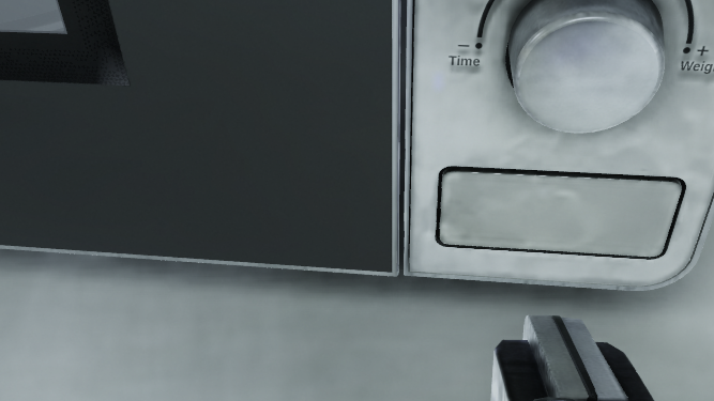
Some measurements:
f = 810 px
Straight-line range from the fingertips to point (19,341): 15.1 centimetres.
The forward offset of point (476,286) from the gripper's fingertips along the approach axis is 7.6 centimetres.
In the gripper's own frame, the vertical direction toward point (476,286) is down.
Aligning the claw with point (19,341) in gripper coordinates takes 13.8 centimetres to the left and 2.4 centimetres down.
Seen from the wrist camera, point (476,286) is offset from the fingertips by 0.5 centimetres to the left.
